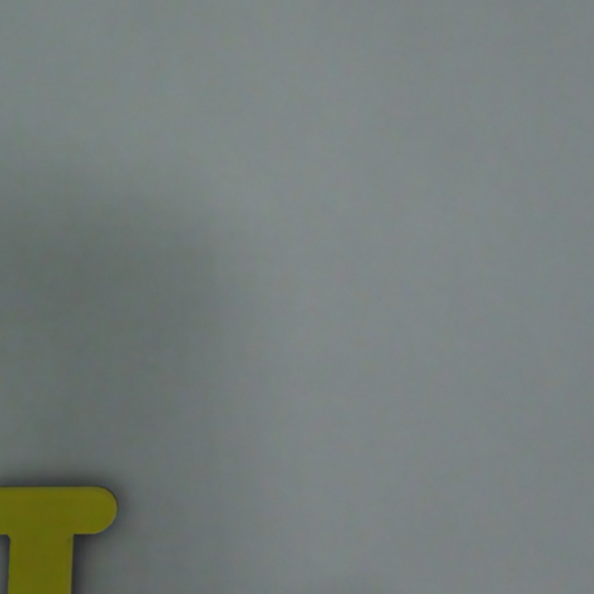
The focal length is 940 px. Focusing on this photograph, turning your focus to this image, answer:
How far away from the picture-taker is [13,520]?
0.510 feet

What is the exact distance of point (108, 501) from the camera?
0.15 m

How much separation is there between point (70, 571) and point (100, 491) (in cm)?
1.4

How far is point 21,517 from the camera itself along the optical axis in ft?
0.51

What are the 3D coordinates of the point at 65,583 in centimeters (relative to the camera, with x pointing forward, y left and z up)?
(15.5, 3.7, -4.6)

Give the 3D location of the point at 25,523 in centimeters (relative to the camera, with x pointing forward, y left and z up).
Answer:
(15.5, 4.4, -3.6)

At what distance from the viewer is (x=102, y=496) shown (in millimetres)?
155

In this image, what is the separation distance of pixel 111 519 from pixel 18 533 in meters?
0.01

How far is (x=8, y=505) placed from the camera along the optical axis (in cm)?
15.5

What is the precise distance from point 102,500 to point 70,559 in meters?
0.01

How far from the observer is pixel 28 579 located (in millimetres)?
155

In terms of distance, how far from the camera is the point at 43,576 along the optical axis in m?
0.15

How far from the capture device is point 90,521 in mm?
155

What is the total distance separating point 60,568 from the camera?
15.5 cm

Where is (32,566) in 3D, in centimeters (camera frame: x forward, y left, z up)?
(15.5, 4.2, -4.3)
